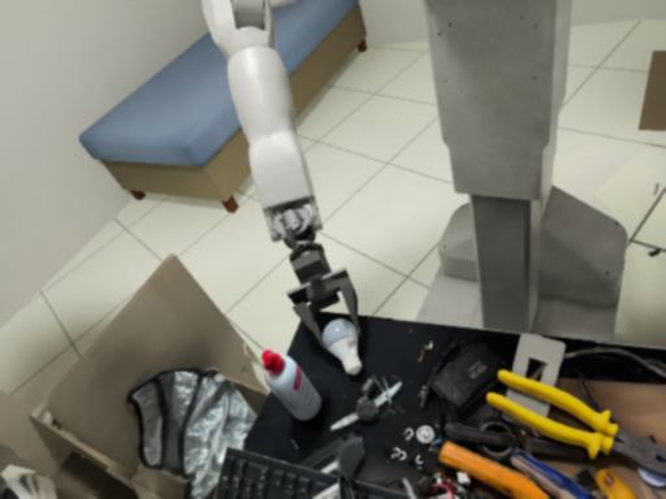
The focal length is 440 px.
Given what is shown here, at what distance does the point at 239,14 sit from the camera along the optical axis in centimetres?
77.9

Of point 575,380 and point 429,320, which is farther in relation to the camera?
point 429,320

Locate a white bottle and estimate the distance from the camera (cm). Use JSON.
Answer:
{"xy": [281, 385], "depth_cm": 57.5}

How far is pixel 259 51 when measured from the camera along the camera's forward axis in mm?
765

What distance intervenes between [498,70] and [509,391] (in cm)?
47.1

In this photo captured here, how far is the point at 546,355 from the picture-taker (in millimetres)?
603

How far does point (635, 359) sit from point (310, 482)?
1.424 ft

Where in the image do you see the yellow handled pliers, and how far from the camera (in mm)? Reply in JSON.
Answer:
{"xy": [605, 443], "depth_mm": 494}

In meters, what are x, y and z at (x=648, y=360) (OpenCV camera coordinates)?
(0.403, 0.142, 0.568)

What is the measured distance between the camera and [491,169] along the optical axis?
823 millimetres

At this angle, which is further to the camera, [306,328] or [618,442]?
[306,328]

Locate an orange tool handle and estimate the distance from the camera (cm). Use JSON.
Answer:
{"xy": [462, 460], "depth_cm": 52.7}

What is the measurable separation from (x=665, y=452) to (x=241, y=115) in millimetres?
749

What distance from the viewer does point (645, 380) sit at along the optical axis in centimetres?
55.4

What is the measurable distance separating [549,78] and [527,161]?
0.156 metres

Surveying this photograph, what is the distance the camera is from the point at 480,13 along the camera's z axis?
0.633m

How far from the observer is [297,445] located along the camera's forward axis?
0.629 metres

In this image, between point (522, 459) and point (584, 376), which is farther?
point (584, 376)

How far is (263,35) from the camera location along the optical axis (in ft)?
2.571

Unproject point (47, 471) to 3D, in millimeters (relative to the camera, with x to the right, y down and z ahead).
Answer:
(-904, 702, 1408)
